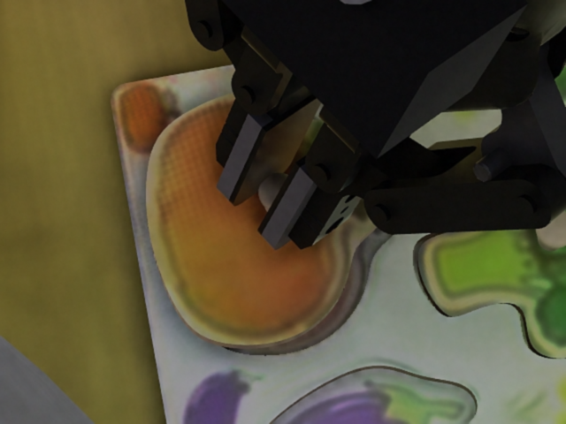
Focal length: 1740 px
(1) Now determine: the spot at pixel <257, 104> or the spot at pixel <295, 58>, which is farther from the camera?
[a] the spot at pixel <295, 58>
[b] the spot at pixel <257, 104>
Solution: b
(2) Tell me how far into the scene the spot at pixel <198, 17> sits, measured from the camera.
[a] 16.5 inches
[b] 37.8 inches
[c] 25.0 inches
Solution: a
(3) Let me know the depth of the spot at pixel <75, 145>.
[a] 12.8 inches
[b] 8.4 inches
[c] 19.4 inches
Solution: c
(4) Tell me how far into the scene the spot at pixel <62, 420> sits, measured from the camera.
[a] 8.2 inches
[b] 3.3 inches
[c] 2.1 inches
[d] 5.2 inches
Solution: d
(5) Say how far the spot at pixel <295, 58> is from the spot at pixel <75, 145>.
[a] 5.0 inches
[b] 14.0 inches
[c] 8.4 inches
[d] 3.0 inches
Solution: c
